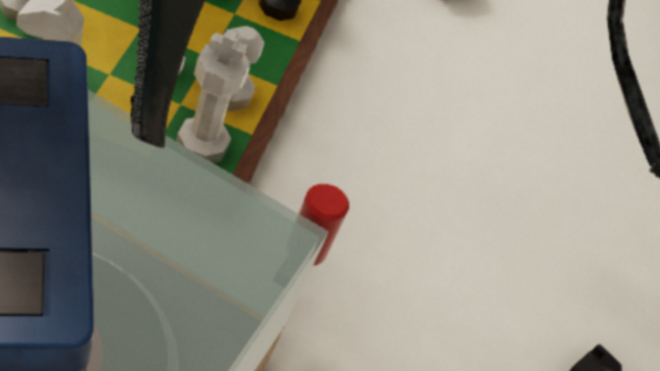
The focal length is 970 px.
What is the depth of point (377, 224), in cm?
44.4
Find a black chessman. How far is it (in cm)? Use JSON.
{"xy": [278, 3], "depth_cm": 49.1}
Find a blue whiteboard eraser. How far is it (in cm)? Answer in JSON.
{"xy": [17, 149], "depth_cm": 27.6}
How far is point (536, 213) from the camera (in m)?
0.469
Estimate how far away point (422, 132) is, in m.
0.486
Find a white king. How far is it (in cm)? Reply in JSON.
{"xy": [200, 131], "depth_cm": 42.0}
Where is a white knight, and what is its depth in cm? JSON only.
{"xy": [40, 11], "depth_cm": 40.1}
